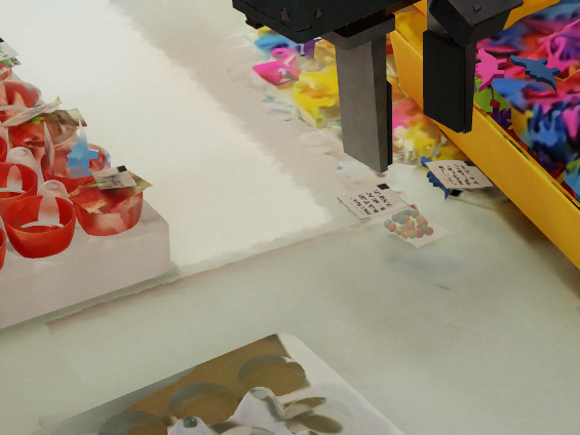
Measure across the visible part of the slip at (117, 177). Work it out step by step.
Actual size ~ 1.5 cm
Edge pixels: (96, 183), (130, 175)
Size in pixels = sqrt((130 - 96)**2 + (183 - 175)**2) = 35 px
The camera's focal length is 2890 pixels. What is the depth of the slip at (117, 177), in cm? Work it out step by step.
Depth = focal length * actual size / size in pixels = 2890 * 1.5 / 35 = 123.9 cm
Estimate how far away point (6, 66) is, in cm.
130.1
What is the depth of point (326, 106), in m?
1.328
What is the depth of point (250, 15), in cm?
114.6
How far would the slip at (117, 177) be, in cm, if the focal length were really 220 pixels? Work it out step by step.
Depth = focal length * actual size / size in pixels = 220 * 1.5 / 35 = 9.4 cm
